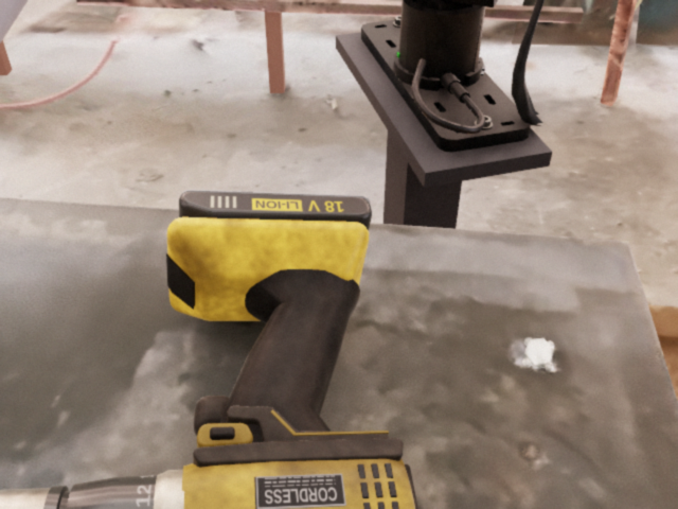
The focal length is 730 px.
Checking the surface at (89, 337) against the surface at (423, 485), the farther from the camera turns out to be the surface at (89, 337).
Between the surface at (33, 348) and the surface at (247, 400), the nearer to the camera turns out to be the surface at (247, 400).
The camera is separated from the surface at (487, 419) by 13.9 inches.
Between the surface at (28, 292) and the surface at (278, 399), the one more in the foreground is the surface at (278, 399).
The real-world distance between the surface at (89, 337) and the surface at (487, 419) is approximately 8.4 inches.
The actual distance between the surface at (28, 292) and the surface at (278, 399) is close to 7.8 inches.
